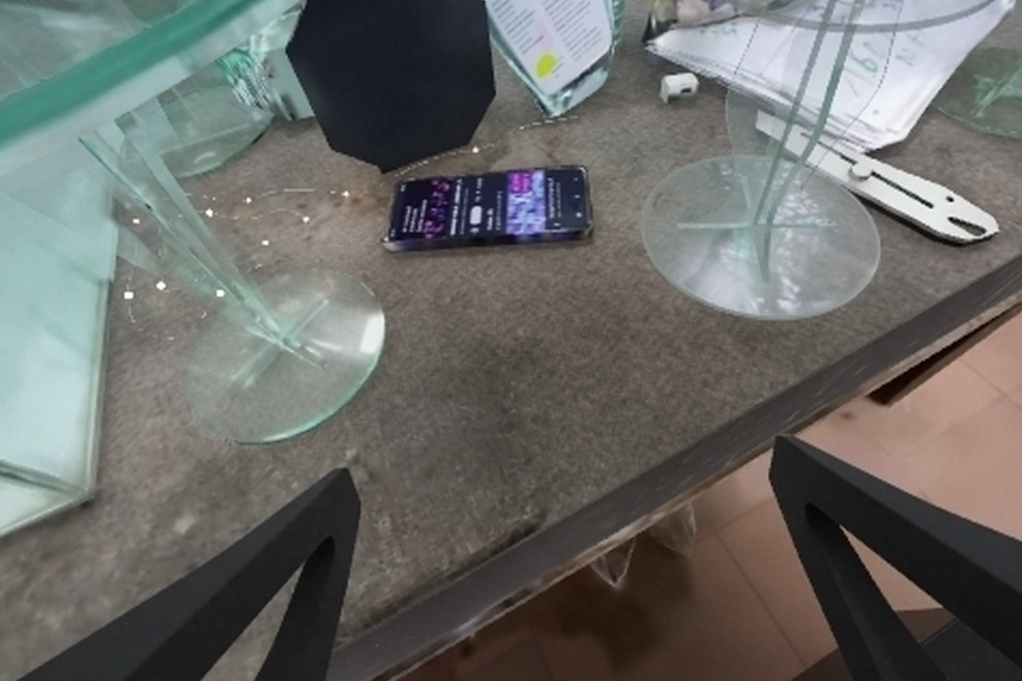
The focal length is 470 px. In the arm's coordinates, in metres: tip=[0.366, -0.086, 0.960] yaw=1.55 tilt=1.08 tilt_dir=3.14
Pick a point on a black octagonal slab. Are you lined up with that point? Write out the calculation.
Black octagonal slab: pixel (393, 91)
Spot straight below the gripper: (580, 612)
Gap right in the image ≈ -0.100 m
Gap up in the image ≈ 0.309 m
Image right, in the arm's axes = (cos(yaw), sin(yaw)) = (cos(1.55), sin(1.55)) = (0.021, 1.000)
Image up, in the arm's axes = (-sin(yaw), cos(yaw)) = (-1.000, 0.021)
Move = gap right × image right + gap up × image up = -0.100 × (0.021, 1.000) + 0.309 × (-1.000, 0.021) = (-0.311, -0.094) m
Target = tip + move = (0.366, -0.086) + (-0.311, -0.094) = (0.055, -0.180) m
Distance to move = √((-0.311)² + (-0.094)²) = 0.325 m
Lined up (within 0.02 m)? 0.325 ≥ 0.02, so no
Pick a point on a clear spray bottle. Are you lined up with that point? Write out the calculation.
Clear spray bottle: pixel (550, 52)
Spot straight below the gripper: (580, 612)
Gap right in the image ≈ 0.020 m (as if seen from straight overhead; perspective puts the point's pixel left of the landing spot)
Gap up in the image ≈ 0.368 m
Image right, in the arm's axes = (cos(yaw), sin(yaw)) = (cos(1.55), sin(1.55)) = (0.021, 1.000)
Image up, in the arm's axes = (-sin(yaw), cos(yaw)) = (-1.000, 0.021)
Move = gap right × image right + gap up × image up = 0.020 × (0.021, 1.000) + 0.368 × (-1.000, 0.021) = (-0.368, 0.028) m
Target = tip + move = (0.366, -0.086) + (-0.368, 0.028) = (-0.002, -0.058) m
Distance to move = √((-0.368)² + 0.028²) = 0.369 m
Lined up (within 0.02 m)? 0.369 ≥ 0.02, so no
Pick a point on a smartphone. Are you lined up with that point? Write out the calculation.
Smartphone: pixel (449, 213)
Spot straight below the gripper: (580, 612)
Gap right in the image ≈ -0.068 m
Gap up in the image ≈ 0.232 m
Image right, in the arm's axes = (cos(yaw), sin(yaw)) = (cos(1.55), sin(1.55)) = (0.021, 1.000)
Image up, in the arm's axes = (-sin(yaw), cos(yaw)) = (-1.000, 0.021)
Move = gap right × image right + gap up × image up = -0.068 × (0.021, 1.000) + 0.232 × (-1.000, 0.021) = (-0.233, -0.063) m
Target = tip + move = (0.366, -0.086) + (-0.233, -0.063) = (0.133, -0.149) m
Distance to move = √((-0.233)² + (-0.063)²) = 0.241 m
Lined up (within 0.02 m)? 0.241 ≥ 0.02, so no
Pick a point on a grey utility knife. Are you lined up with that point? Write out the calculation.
Grey utility knife: pixel (887, 198)
Spot straight below the gripper: (580, 612)
Gap right in the image ≈ 0.232 m
Gap up in the image ≈ 0.201 m
Image right, in the arm's axes = (cos(yaw), sin(yaw)) = (cos(1.55), sin(1.55)) = (0.021, 1.000)
Image up, in the arm's axes = (-sin(yaw), cos(yaw)) = (-1.000, 0.021)
Move = gap right × image right + gap up × image up = 0.232 × (0.021, 1.000) + 0.201 × (-1.000, 0.021) = (-0.196, 0.236) m
Target = tip + move = (0.366, -0.086) + (-0.196, 0.236) = (0.170, 0.150) m
Distance to move = √((-0.196)² + 0.236²) = 0.307 m
Lined up (within 0.02 m)? 0.307 ≥ 0.02, so no
